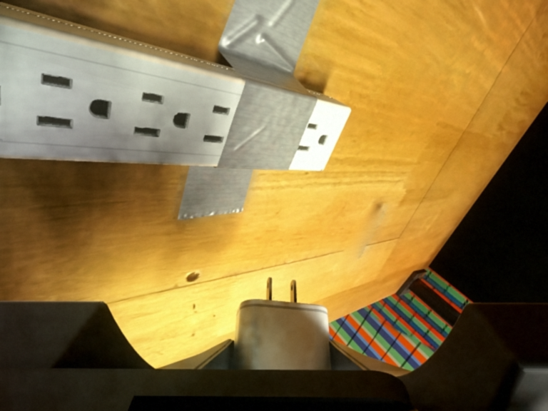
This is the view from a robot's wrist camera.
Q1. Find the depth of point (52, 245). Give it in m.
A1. 0.152 meters

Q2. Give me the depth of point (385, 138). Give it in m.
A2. 0.272 meters

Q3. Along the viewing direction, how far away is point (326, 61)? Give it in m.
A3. 0.188 meters

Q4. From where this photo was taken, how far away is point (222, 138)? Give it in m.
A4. 0.141 meters

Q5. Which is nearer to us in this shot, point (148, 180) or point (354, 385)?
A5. point (354, 385)

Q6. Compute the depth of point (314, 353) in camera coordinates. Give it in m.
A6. 0.138 meters

